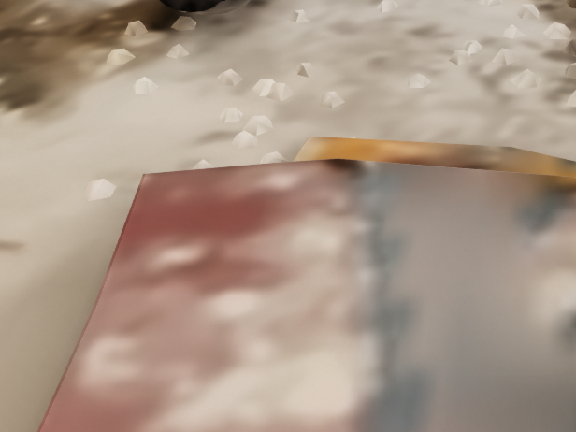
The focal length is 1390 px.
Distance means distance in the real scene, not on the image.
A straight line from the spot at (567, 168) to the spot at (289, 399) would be 10 cm long.
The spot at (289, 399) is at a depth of 22 cm.
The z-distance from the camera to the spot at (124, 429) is 22 cm.
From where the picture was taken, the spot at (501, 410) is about 21 cm away.
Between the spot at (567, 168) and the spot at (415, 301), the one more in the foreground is the spot at (415, 301).
